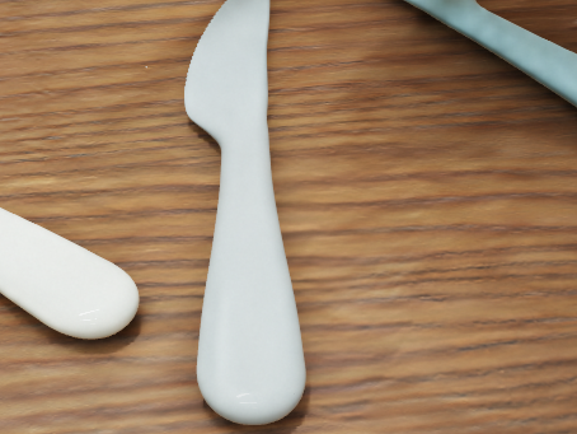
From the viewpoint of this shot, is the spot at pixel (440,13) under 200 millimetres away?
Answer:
no
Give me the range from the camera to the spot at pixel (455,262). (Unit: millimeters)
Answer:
308
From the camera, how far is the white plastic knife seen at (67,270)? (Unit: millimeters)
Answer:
281
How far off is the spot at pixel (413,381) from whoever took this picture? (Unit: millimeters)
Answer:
278
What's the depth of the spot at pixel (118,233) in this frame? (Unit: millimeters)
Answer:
307
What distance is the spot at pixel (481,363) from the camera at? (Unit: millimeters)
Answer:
284
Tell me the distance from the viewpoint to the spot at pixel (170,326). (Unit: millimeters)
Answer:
284
